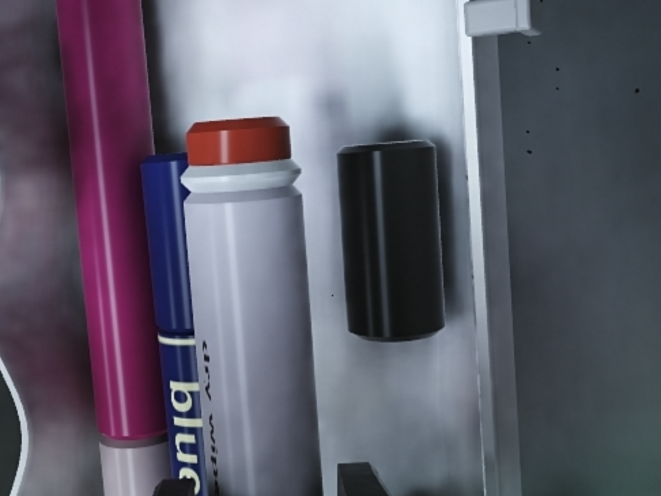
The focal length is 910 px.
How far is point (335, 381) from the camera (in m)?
0.161
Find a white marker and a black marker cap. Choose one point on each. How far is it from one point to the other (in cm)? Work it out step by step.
White marker: at (233, 271), depth ≈ 11.0 cm
Black marker cap: at (392, 186), depth ≈ 13.7 cm
Gap in the image plane ≈ 2.6 cm
Depth gap = 13.7 - 11.0 = 2.7 cm
Total distance = √(gap in the image plane² + depth gap²) = √(2.6² + 2.7²) = 3.7 cm
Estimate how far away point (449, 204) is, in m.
0.149
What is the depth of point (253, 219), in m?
0.109
